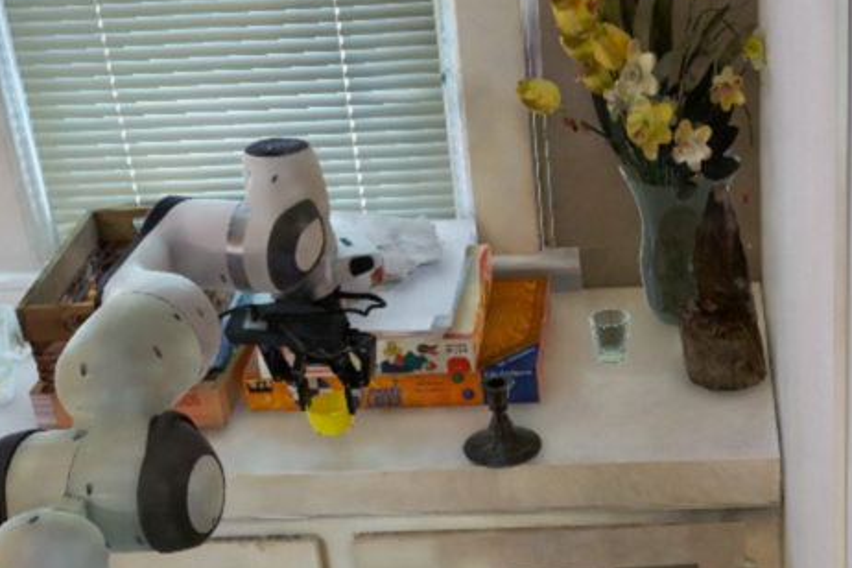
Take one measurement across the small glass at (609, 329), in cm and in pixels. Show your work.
Physical span ≈ 7.5 cm
Edges: (609, 308), (609, 364)
Span in pixels = 364 - 308 = 56 px
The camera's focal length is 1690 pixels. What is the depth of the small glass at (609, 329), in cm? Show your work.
Distance from the camera = focal length · physical span / span in pixels = 1690 · 7.5 / 56 = 226.3 cm
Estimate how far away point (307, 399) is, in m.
2.01
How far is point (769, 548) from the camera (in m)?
2.08
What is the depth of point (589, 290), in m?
2.38
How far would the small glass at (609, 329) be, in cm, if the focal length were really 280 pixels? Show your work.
Distance from the camera = focal length · physical span / span in pixels = 280 · 7.5 / 56 = 37.5 cm
